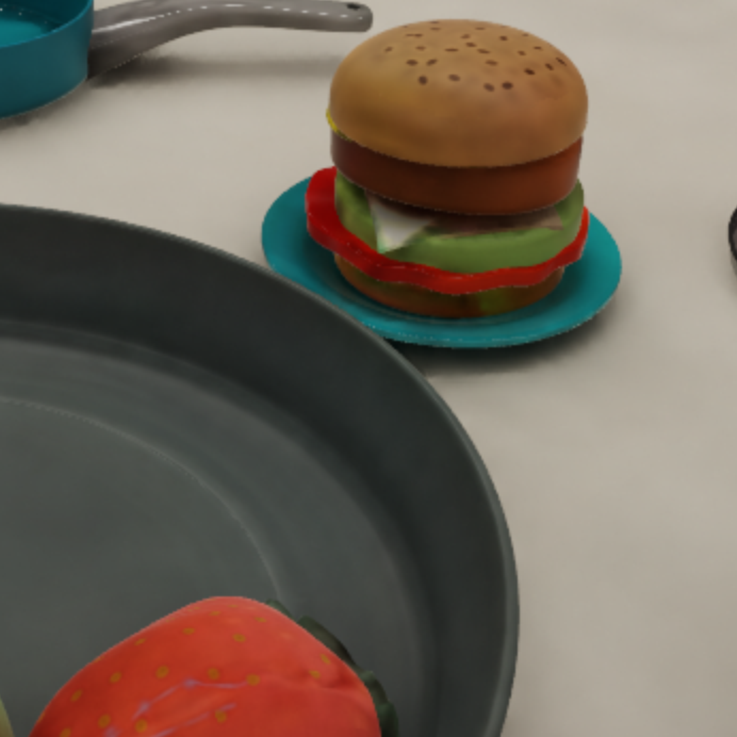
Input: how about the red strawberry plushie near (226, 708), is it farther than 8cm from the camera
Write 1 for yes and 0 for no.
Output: 1
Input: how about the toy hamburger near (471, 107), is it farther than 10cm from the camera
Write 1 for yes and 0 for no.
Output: 1
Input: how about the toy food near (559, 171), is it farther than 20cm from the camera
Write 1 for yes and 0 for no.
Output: 1
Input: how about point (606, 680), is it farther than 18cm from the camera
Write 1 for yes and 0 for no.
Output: 1
